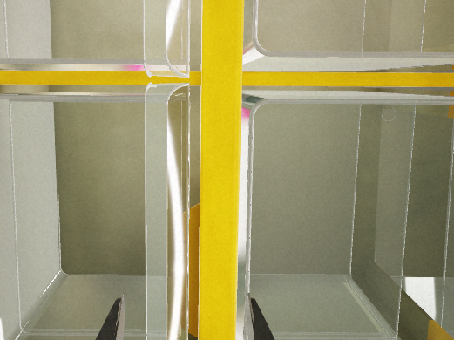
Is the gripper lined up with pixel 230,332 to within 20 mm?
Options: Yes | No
No
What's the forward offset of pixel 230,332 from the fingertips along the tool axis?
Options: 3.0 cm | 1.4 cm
1.4 cm
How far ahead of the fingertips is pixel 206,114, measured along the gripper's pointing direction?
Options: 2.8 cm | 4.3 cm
4.3 cm
